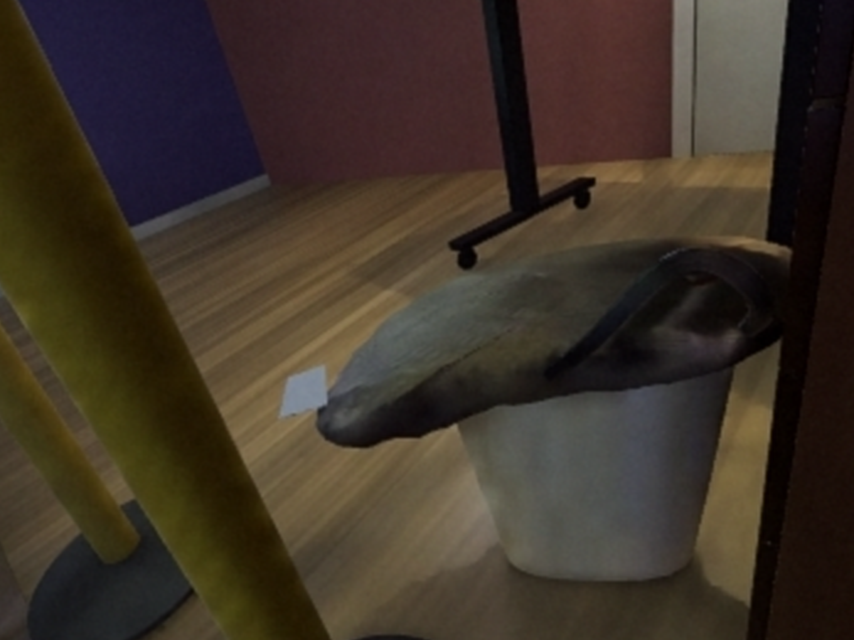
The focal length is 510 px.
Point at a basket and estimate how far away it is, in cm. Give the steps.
Position in the image: (616, 409)
Endpoints: (280, 408), (726, 408)
Span in pixels = 726 - 280 = 446 px
Actual span ≈ 47.6 cm
Depth = focal length · actual span / span in pixels = 510 · 47.6 / 446 = 54.4 cm
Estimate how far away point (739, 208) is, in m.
1.614
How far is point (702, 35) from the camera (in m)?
1.940
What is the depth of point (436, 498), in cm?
90.9
